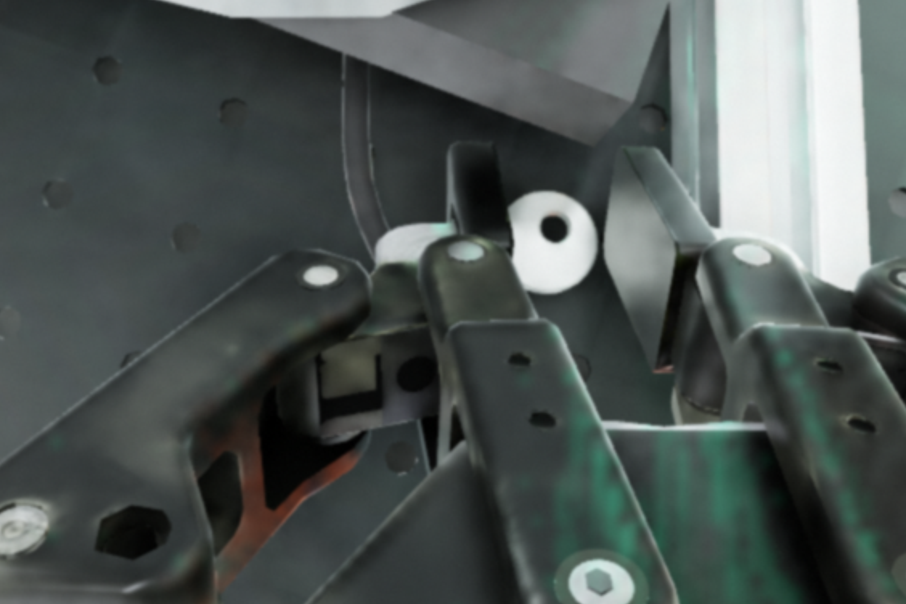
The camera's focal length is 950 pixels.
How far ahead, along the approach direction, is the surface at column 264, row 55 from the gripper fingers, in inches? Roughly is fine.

Roughly 1 inch ahead of the tips.

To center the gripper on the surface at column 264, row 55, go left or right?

The answer is left.

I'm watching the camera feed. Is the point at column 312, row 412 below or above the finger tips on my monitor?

In the shot, the point at column 312, row 412 is below the finger tips.

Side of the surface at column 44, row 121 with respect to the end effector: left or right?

I'm going with left.

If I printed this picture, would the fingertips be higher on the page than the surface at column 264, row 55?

No.

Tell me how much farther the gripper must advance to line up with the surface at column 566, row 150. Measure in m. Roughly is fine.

Looks like 0.02 meters.

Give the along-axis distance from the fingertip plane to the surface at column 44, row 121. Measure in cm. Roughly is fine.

Around 2 centimeters forward.

